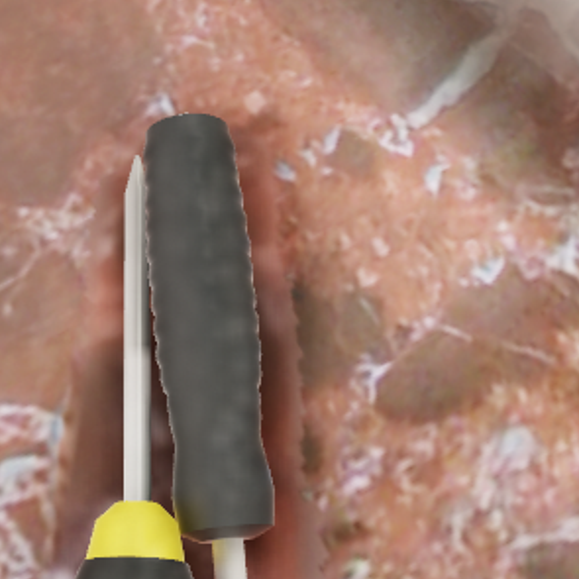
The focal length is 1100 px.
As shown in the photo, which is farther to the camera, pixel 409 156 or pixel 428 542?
pixel 409 156

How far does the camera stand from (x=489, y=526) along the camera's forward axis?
0.199 m

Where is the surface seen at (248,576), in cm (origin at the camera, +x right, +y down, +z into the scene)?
(-0.7, 5.1, 19.5)

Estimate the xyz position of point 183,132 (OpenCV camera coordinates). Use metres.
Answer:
(-0.019, -0.029, 0.201)

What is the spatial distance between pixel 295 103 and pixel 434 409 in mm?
69

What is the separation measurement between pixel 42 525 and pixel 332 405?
5.8 cm

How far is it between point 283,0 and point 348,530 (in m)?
0.111

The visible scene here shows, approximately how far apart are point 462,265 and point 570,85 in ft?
0.148

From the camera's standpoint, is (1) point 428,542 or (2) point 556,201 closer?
(1) point 428,542

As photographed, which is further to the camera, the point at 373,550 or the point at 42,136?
the point at 42,136

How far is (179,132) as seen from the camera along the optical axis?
0.661 ft

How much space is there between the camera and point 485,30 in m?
0.232

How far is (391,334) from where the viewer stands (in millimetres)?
210

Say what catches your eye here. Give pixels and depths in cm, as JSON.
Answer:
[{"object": "black screwdriver", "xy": [181, 228], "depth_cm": 19.5}]

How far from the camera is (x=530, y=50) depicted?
230 mm

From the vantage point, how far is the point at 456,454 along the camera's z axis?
0.203 m

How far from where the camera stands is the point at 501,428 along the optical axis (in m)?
0.204

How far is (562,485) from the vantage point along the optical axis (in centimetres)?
20.1
